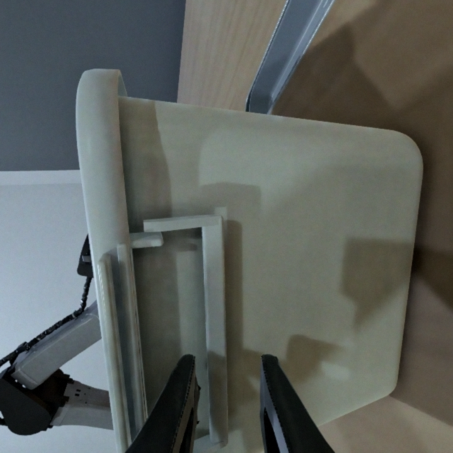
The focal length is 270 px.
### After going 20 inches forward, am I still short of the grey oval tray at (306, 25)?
No.

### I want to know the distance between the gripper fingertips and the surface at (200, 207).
2.2 inches.

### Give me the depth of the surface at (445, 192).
4.8 inches.

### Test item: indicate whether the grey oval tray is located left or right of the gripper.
Right.

